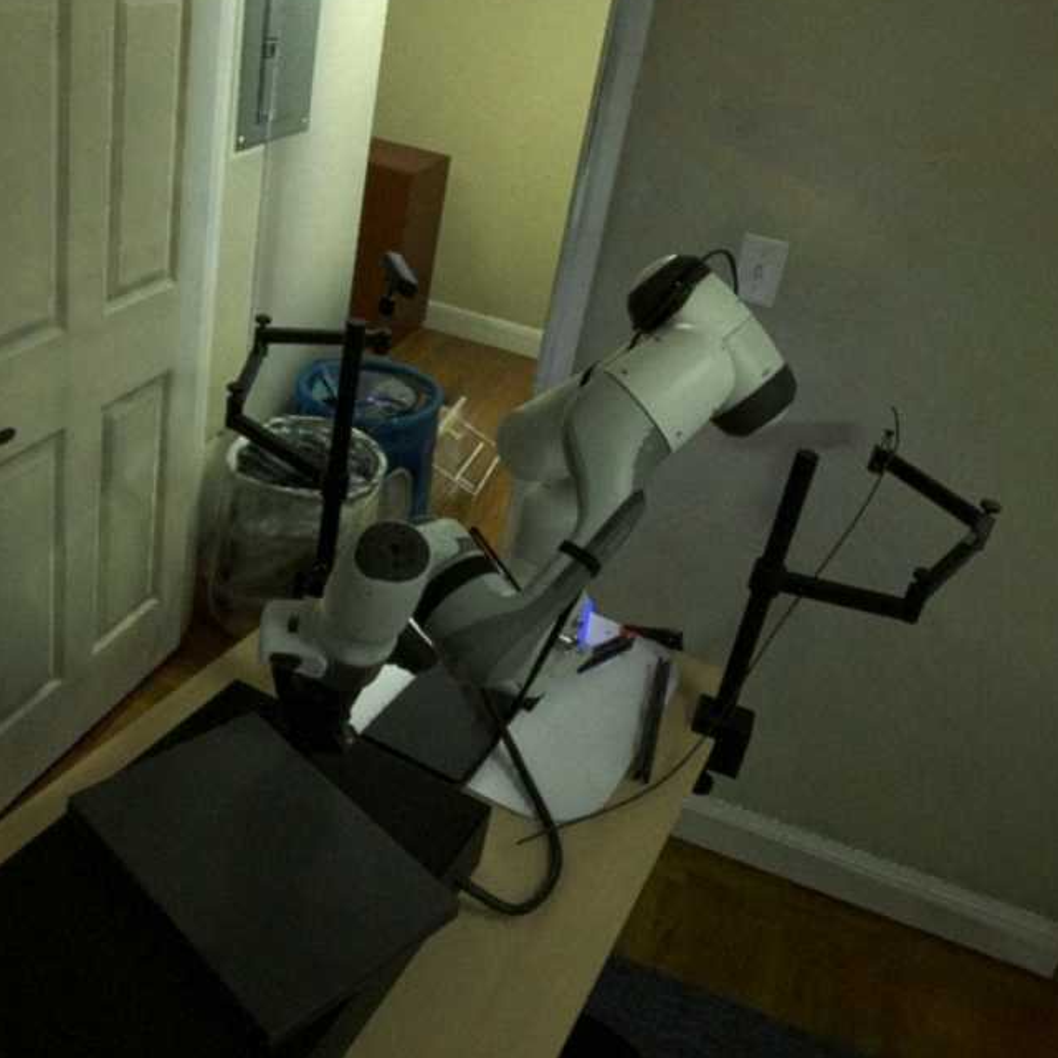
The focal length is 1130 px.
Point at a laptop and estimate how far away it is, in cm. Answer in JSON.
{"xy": [338, 911], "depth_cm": 105.5}
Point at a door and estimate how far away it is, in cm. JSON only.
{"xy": [86, 32], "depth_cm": 183.8}
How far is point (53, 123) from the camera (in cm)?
183.4
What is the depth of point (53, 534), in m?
2.185
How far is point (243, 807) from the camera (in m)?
1.153
